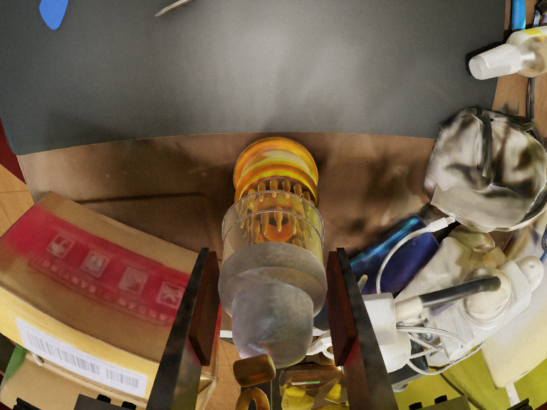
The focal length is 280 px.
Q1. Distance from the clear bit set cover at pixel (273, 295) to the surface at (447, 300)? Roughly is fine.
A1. 12 cm

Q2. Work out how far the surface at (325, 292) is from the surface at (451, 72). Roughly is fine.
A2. 16 cm

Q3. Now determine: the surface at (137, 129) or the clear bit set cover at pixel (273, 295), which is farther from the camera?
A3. the surface at (137, 129)

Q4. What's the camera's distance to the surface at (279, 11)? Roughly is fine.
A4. 13 cm

